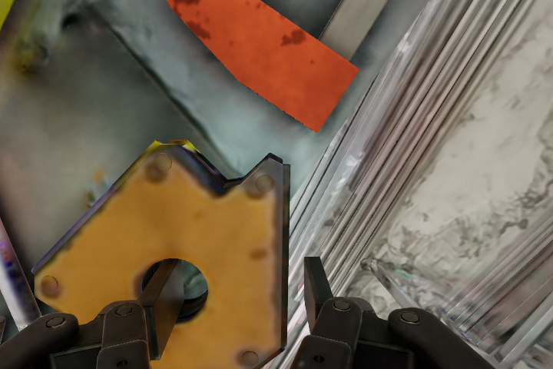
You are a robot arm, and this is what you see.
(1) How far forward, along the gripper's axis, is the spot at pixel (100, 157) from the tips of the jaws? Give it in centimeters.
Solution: 1.0 centimeters.
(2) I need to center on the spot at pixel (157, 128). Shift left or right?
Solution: Left.
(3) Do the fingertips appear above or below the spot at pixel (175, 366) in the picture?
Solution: Above.
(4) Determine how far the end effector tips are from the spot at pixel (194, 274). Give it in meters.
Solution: 0.026 meters.
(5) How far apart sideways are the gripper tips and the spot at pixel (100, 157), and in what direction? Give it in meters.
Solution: 0.063 meters left.
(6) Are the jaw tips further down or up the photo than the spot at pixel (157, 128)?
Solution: Down.
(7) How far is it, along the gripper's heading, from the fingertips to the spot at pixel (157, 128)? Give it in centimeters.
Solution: 0.9 centimeters.
